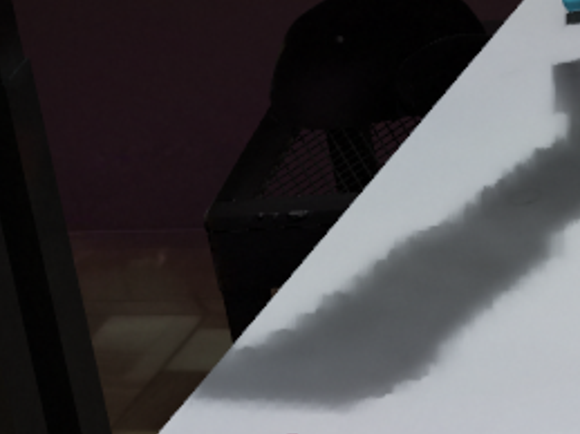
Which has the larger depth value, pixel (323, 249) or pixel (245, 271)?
pixel (245, 271)

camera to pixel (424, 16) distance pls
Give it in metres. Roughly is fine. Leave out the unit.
4.3

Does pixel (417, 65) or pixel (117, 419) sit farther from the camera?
pixel (117, 419)

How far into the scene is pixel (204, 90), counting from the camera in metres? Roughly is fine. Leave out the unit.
5.5

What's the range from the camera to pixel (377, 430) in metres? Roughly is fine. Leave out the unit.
3.1

